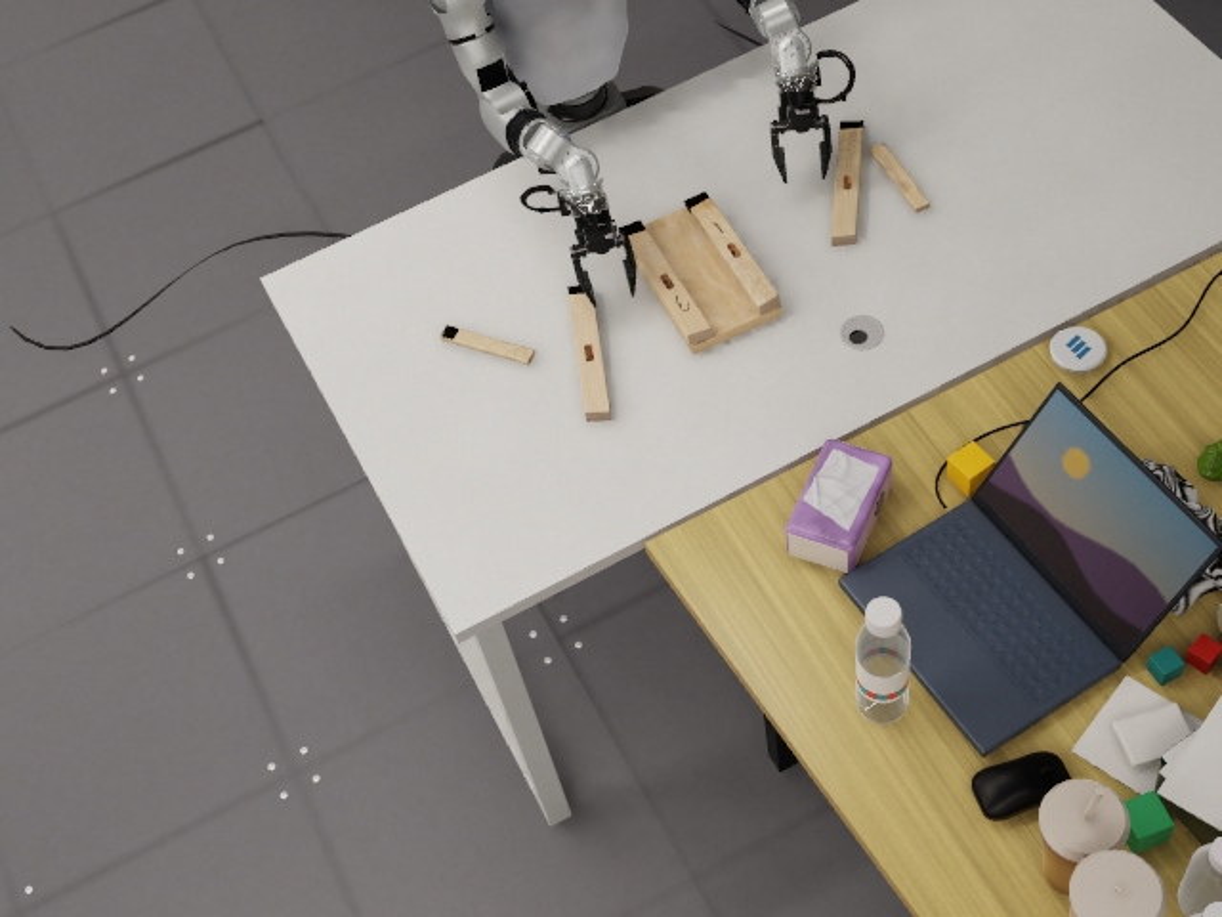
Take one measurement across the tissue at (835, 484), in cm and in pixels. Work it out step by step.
Actual size ≈ 6.8 cm
Edges: (816, 475), (864, 499)
Size in pixels = √((864 − 816)² + (499 − 475)²) = 54 px
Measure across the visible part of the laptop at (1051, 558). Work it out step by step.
Actual size ≈ 36.4 cm
Edges: (917, 679), (1151, 470)
Size in pixels = √((1151 − 917)² + (679 − 470)²) = 314 px
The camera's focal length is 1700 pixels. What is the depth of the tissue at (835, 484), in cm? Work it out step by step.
Distance from the camera = focal length × actual size ÷ size in pixels = 1700 × 6.8 ÷ 54 = 214.1 cm
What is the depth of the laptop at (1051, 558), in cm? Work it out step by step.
Distance from the camera = focal length × actual size ÷ size in pixels = 1700 × 36.4 ÷ 314 = 197.1 cm
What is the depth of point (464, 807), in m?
2.82
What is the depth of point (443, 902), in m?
2.73
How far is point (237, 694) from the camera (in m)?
2.99
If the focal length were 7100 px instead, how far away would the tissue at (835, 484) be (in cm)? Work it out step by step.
Distance from the camera = focal length × actual size ÷ size in pixels = 7100 × 6.8 ÷ 54 = 894.1 cm
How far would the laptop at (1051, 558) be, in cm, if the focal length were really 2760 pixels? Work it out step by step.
Distance from the camera = focal length × actual size ÷ size in pixels = 2760 × 36.4 ÷ 314 = 319.9 cm
